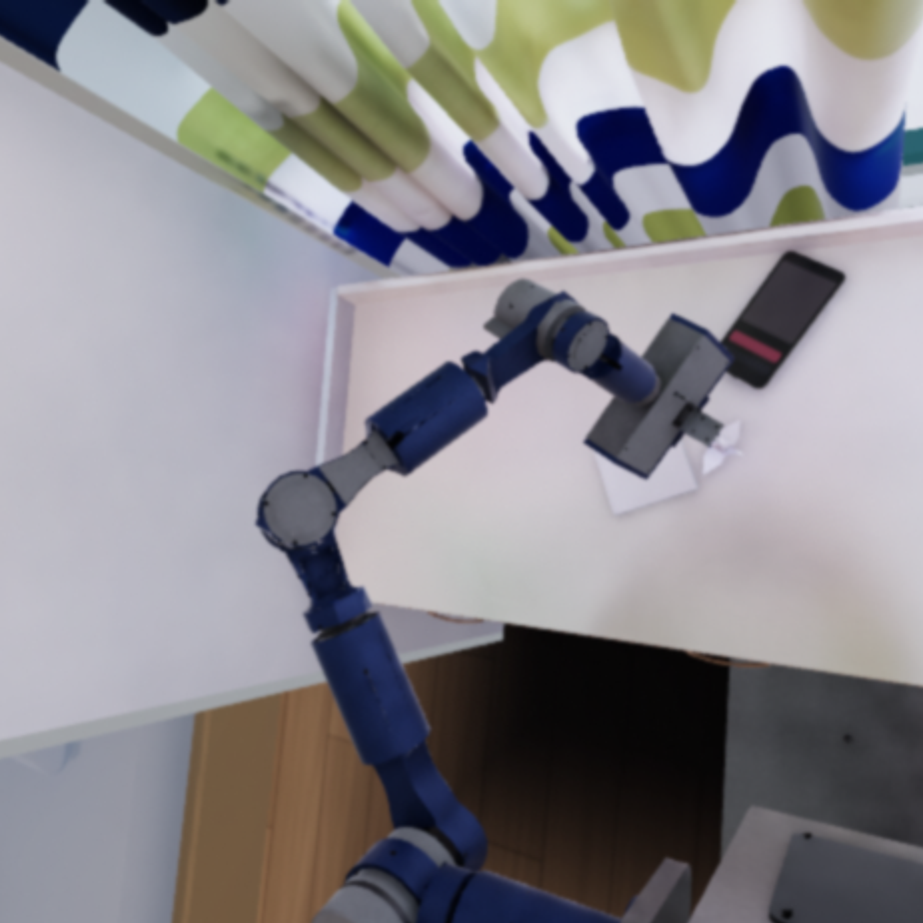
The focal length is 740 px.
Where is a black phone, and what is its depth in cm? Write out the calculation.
Position in the image: (794, 306)
Edges: (751, 298), (804, 337)
Size in pixels = √((804 - 751)² + (337 - 298)²) = 66 px
Real size ≈ 7.6 cm
Depth = focal length · real size / size in pixels = 740 · 7.6 / 66 = 85.2 cm
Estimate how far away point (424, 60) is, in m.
0.753
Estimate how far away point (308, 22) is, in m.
0.713
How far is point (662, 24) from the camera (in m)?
0.674
